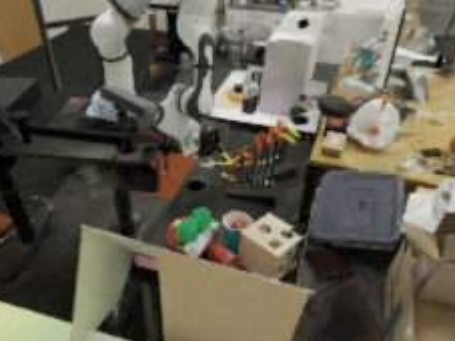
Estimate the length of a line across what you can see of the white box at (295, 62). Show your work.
True size ≈ 30.0 cm
Endpoints: (264, 56), (314, 66)
Apparent size = √((314 − 264)² + (66 − 56)²) = 51 px
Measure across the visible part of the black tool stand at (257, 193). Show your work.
True size ≈ 19.8 cm
Endpoints: (226, 193), (276, 193)
Apparent size = 276 − 226 = 50 px
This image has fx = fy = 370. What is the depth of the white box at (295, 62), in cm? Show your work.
Depth = focal length × true size / apparent size = 370 × 30.0 / 51 = 217.6 cm
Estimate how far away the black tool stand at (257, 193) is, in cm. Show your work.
Depth = focal length × true size / apparent size = 370 × 19.8 / 50 = 146.5 cm
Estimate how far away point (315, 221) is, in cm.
122.5
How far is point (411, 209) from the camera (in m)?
1.140
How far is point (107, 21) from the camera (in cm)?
126.6
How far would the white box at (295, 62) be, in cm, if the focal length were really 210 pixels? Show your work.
Depth = focal length × true size / apparent size = 210 × 30.0 / 51 = 123.5 cm
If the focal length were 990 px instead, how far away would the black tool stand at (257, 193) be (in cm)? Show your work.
Depth = focal length × true size / apparent size = 990 × 19.8 / 50 = 392.0 cm
